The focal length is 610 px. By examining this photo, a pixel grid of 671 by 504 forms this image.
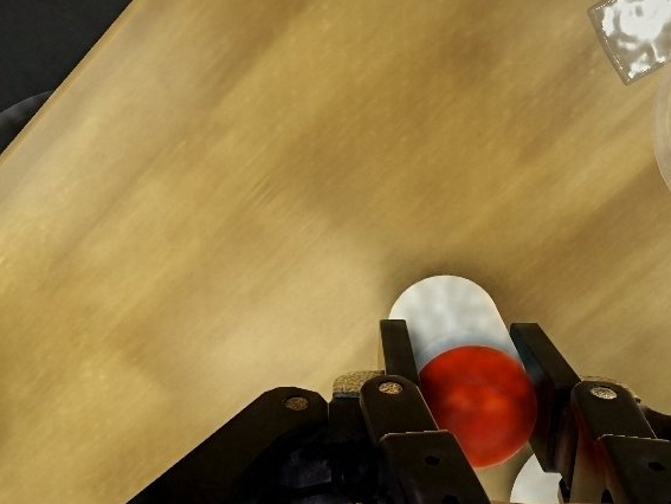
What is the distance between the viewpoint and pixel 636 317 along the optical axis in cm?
20.2

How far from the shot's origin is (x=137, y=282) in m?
0.20

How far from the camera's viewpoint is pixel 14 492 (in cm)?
22.3

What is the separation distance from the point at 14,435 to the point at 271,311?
0.10m

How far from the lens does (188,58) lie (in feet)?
0.59

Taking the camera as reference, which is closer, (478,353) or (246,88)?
(478,353)

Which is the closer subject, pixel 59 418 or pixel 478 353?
pixel 478 353

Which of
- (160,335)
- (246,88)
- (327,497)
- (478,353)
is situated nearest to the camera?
(327,497)

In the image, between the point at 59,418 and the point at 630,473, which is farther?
the point at 59,418

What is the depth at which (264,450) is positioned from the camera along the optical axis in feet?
0.33

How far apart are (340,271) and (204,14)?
8.7 centimetres

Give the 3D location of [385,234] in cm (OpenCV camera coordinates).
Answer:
(1.6, -0.5, 19.5)

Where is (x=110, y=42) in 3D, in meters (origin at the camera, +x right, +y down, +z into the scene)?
(-0.066, -0.061, 0.180)

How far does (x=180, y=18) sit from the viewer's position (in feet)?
0.58

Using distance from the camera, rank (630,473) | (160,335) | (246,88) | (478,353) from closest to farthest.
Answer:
(630,473), (478,353), (246,88), (160,335)

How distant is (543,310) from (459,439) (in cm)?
8.1

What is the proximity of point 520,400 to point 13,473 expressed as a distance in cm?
18.5

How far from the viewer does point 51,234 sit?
19.6cm

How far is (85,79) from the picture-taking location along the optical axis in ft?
0.60

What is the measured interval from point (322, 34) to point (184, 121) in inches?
1.92

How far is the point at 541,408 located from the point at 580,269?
7.5 cm

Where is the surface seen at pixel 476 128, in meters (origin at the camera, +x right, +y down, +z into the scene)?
(0.043, -0.038, 0.186)

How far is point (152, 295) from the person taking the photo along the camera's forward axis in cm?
20.1
